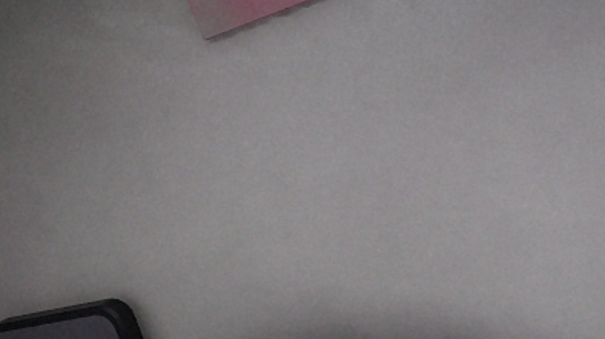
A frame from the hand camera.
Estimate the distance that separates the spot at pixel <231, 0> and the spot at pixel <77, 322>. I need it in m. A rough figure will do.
0.12 m
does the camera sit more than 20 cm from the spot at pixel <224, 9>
no
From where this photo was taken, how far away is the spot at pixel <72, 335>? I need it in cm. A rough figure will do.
15 cm
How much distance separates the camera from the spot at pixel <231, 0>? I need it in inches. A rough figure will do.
4 in
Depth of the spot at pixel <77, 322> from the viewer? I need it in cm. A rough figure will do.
14 cm
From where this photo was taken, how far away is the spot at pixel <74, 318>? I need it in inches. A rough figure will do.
6 in
